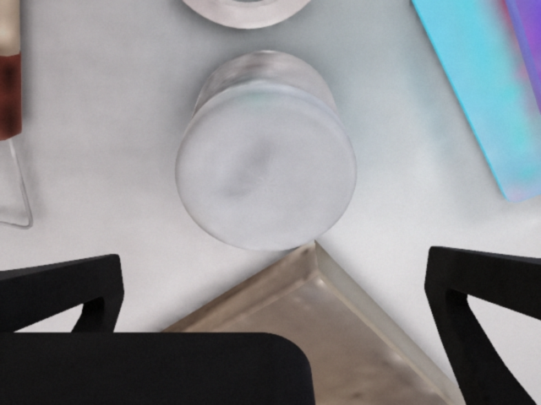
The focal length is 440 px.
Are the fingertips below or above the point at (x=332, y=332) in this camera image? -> above
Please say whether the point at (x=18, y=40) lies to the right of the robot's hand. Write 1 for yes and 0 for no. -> 0
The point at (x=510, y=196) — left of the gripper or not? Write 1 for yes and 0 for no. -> 0
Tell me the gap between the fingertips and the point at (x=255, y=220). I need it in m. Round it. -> 0.03
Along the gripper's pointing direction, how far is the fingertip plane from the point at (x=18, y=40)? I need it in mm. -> 58
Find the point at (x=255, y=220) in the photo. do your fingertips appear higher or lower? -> lower
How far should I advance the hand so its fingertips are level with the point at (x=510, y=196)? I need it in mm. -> 85
